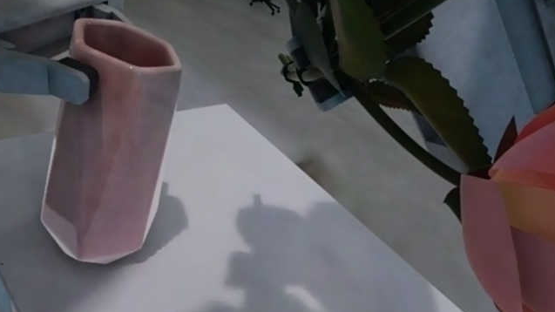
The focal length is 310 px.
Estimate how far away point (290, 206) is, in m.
0.44
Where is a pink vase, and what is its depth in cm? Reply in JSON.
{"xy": [104, 184], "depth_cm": 21.0}
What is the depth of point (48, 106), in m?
1.47
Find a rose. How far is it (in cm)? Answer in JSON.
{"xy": [531, 261], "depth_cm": 5.1}
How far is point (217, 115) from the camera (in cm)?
55.2
